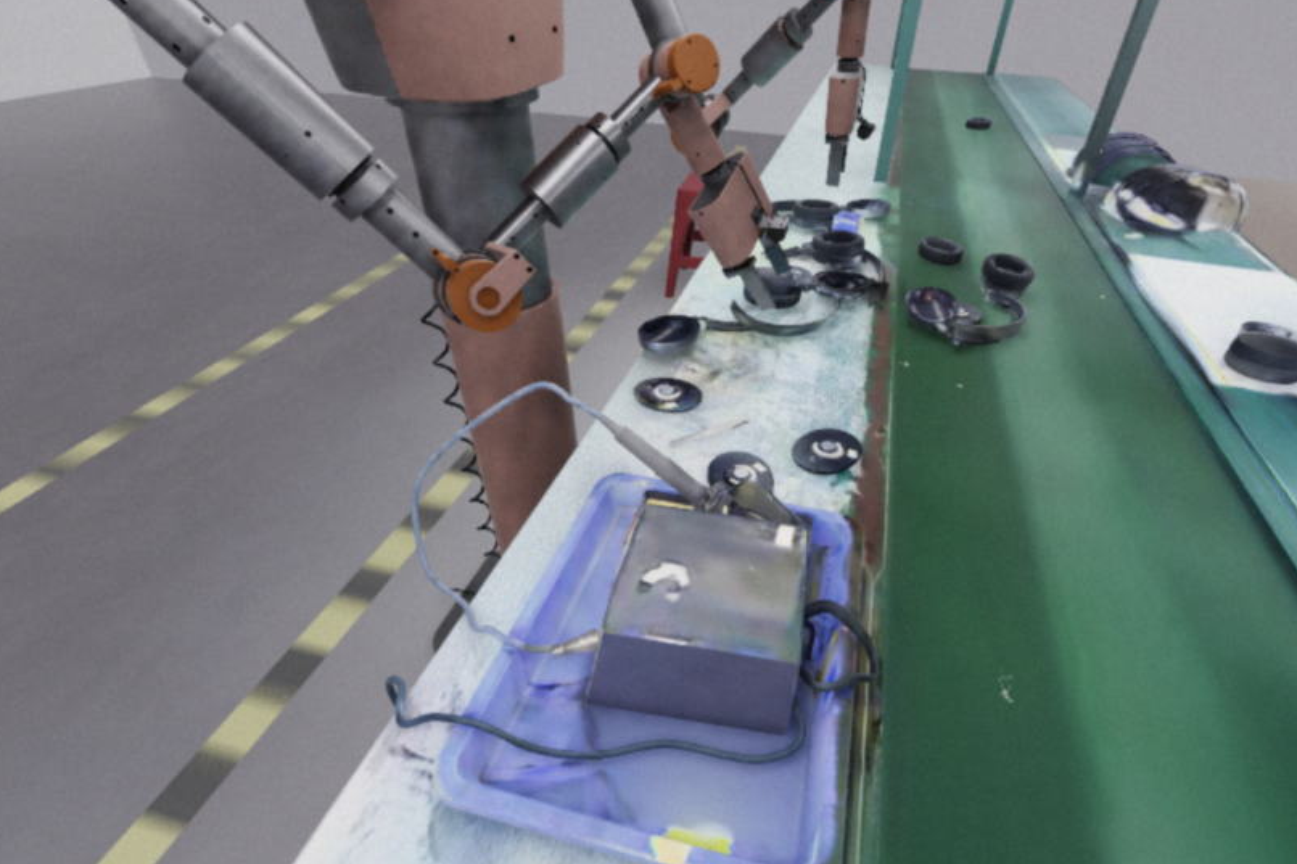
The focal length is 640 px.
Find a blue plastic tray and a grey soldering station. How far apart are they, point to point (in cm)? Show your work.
Blue plastic tray: at (625, 797), depth ≈ 47.2 cm
Grey soldering station: at (679, 657), depth ≈ 46.6 cm
Offset in the image plane ≈ 11.2 cm
Depth offset = 47.2 − 46.6 = 0.6 cm
Total distance = √(offset in the image plane² + depth offset²) = √(11.2² + 0.6²) = 11.2 cm
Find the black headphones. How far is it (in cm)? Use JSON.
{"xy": [687, 327], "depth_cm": 103.1}
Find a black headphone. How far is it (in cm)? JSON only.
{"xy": [837, 242], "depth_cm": 129.9}
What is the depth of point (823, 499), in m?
0.740
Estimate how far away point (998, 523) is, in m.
0.719
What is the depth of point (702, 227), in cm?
77.2
